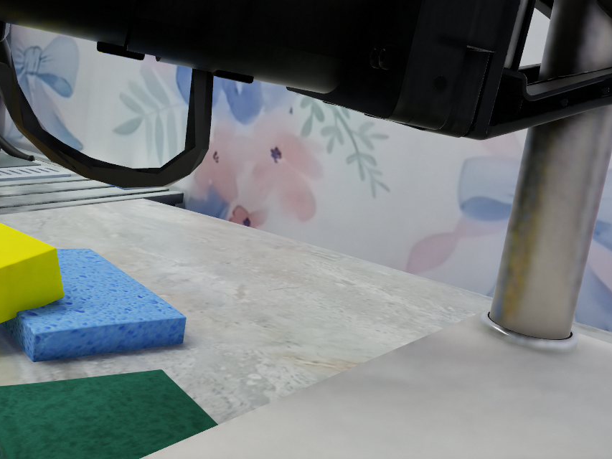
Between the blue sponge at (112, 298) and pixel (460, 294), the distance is 25.9 cm.
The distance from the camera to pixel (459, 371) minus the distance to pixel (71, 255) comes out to -22.6 cm.
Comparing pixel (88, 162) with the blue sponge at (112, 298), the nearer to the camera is pixel (88, 162).
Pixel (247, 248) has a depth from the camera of 57.1 cm.
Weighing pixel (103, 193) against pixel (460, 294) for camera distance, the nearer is pixel (460, 294).
